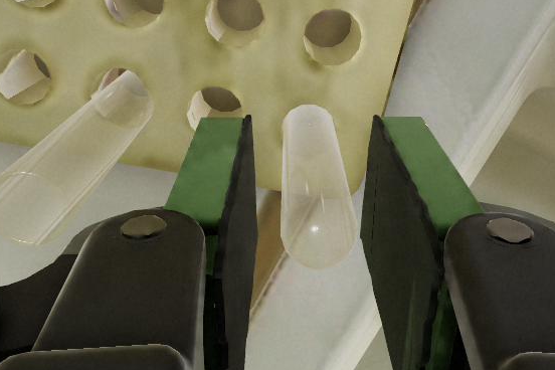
- closest to fingertips? the point at (287,360) / the point at (290,87)
Format: JSON
- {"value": "point at (290,87)"}
